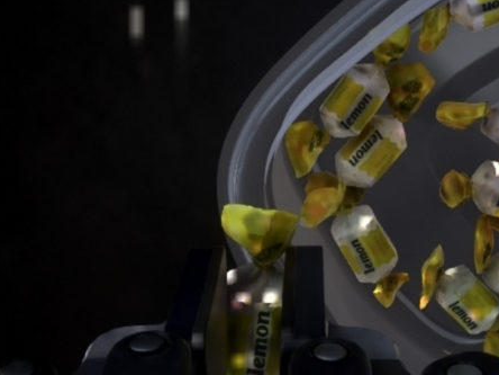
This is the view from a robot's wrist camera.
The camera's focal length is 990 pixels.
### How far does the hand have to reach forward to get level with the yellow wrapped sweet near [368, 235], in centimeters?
About 12.1 centimeters.

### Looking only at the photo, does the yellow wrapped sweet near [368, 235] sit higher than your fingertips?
Yes.

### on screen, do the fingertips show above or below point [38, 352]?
In the photo, the fingertips are above point [38, 352].

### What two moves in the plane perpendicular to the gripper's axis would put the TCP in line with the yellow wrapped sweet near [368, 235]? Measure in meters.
Move 0.031 meters to the right and 0.041 meters down.

